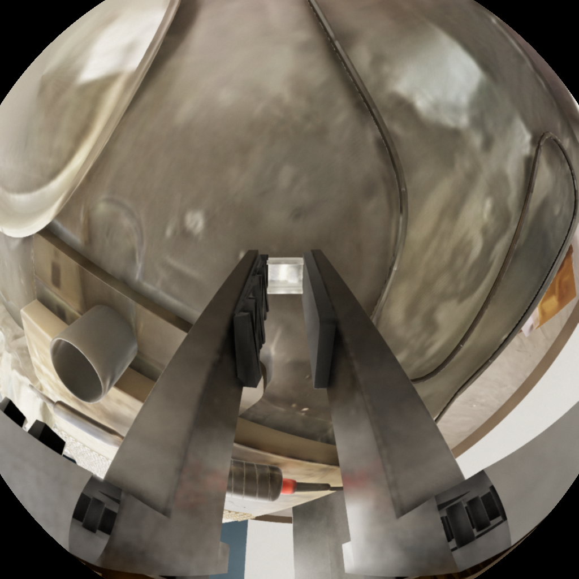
The camera is separated from the grey soldering iron at (269, 483) by 14.4 cm.
Measured point to point, the connector at (279, 281) and the dark grey hollow cylinder at (106, 337) are 10.7 cm apart.
When the black cord at (424, 379) and point (190, 503) are compared by camera distance, the farther is the black cord at (424, 379).
In the real scene, the grey soldering iron at (269, 483) and the black cord at (424, 379) are separated by 14.8 cm, point to point.
The Euclidean distance from point (190, 503) to point (103, 394) measures 13.1 cm.
Relative to the camera, the connector at (279, 281) sits at a depth of 8.8 cm.
